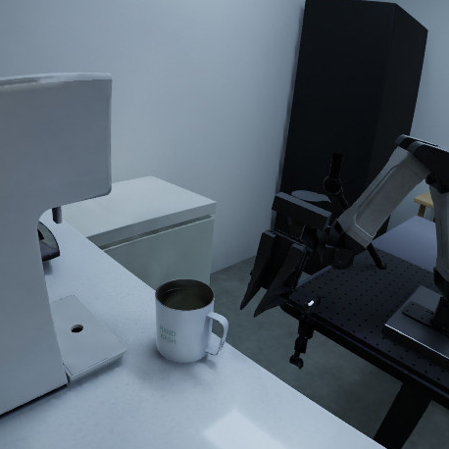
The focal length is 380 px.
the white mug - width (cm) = 9.9
